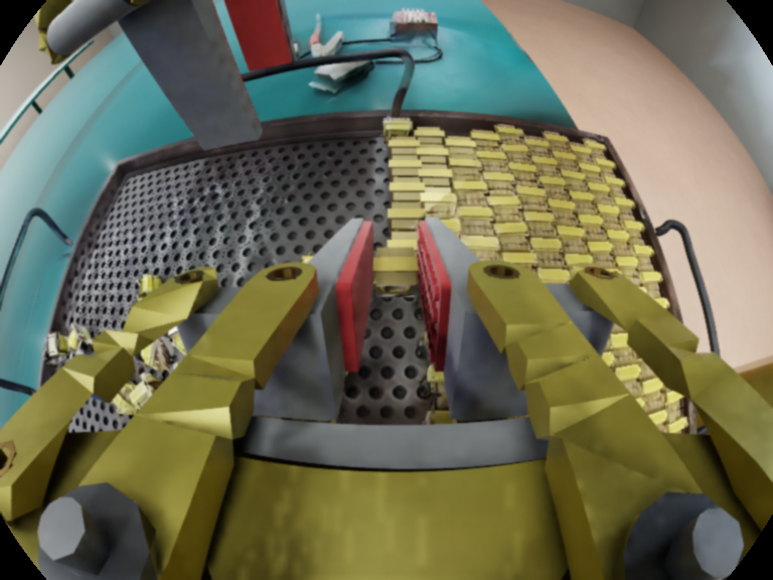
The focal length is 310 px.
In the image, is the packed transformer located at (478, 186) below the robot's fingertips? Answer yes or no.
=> No.
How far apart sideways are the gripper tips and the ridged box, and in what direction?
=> 2.8 cm right.
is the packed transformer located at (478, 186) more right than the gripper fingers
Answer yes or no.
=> Yes.
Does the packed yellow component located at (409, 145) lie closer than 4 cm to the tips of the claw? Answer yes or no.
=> No.
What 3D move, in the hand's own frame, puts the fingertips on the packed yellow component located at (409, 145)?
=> 0.7 cm right, then 3.9 cm up, then 7.2 cm forward.
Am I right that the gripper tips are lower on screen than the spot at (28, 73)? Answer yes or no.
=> Yes.
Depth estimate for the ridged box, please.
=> 22.3 cm.
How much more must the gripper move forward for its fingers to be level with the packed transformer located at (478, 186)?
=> 5.1 cm.
